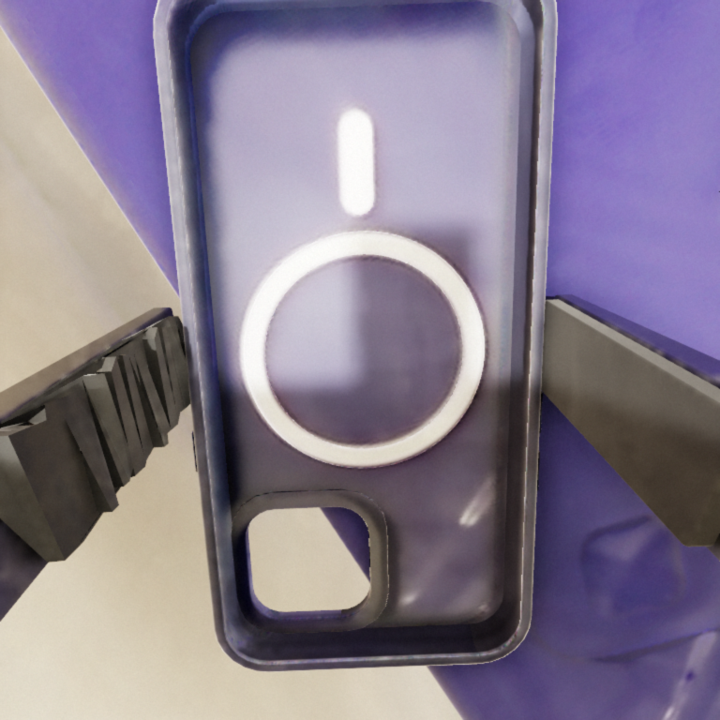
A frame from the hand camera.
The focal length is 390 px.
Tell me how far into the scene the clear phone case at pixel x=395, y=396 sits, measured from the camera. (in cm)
9.2 cm
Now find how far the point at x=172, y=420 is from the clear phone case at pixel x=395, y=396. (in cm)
4.8 cm
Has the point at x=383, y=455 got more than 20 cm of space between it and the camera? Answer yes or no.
No
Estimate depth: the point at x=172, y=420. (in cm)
7.7 cm
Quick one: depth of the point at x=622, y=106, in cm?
8.5 cm
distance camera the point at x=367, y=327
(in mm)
89 mm
